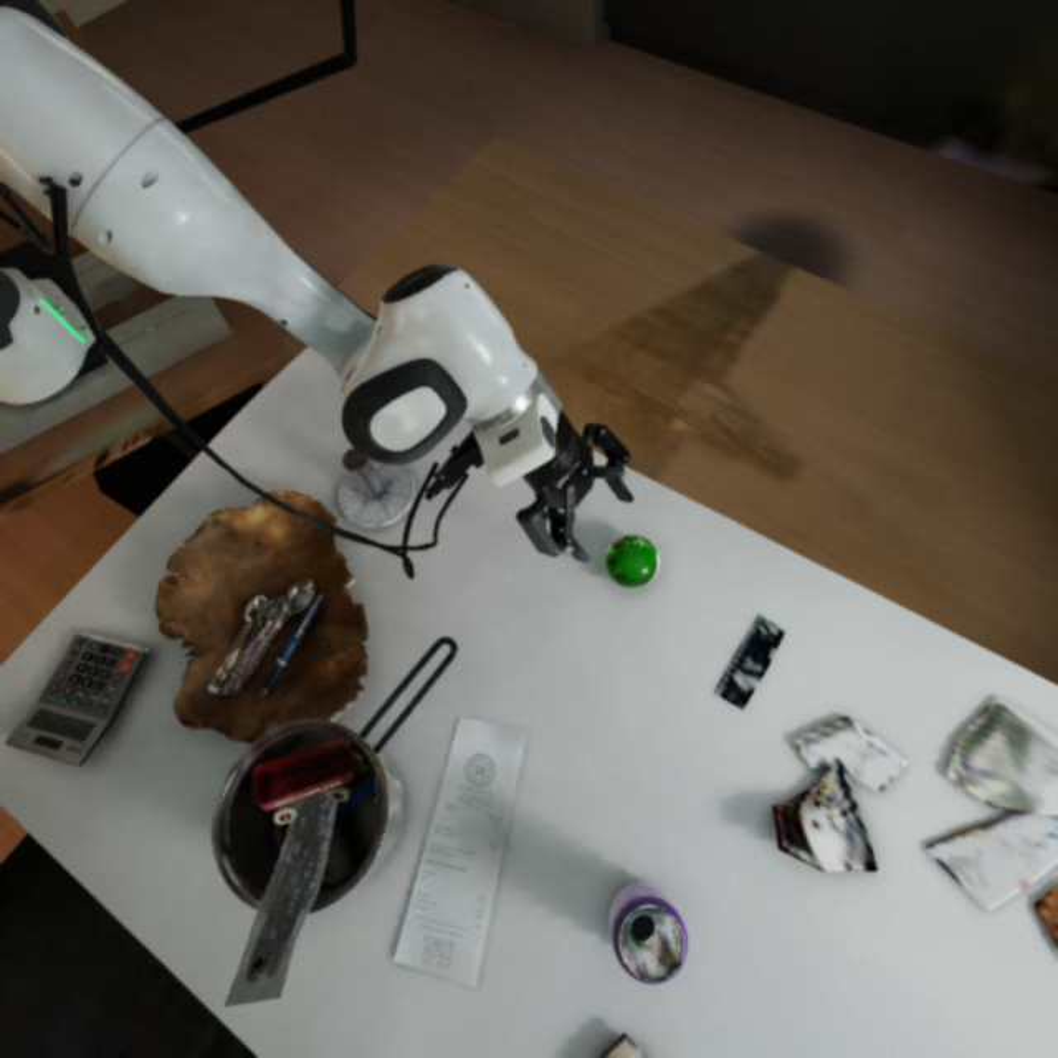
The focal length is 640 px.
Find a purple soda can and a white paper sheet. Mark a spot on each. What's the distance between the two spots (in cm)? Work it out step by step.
Purple soda can: at (653, 956), depth ≈ 53.1 cm
White paper sheet: at (448, 860), depth ≈ 67.7 cm
Gap in the image plane ≈ 19.0 cm
Depth gap = 67.7 − 53.1 = 14.6 cm
Total distance = √(gap in the image plane² + depth gap²) = √(19.0² + 14.6²) = 24.0 cm
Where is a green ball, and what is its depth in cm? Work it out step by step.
Location: (642, 561)
Opposite edges: (603, 561), (659, 561)
Size in the image = 659 − 603 = 56 px
Actual size ≈ 6.6 cm
Distance from the camera = focal length × actual size ÷ size in the image = 640 × 6.6 ÷ 56 = 75.4 cm
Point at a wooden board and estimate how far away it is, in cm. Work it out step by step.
Location: (215, 592)
Opposite edges: (183, 639), (350, 596)
Size in the image = √((350 − 183)² + (639 − 596)²) = 172 px
Actual size ≈ 20.0 cm
Distance from the camera = focal length × actual size ÷ size in the image = 640 × 20.0 ÷ 172 = 74.4 cm
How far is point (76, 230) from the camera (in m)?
0.44
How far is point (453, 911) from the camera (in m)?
0.66
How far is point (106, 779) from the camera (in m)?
0.74
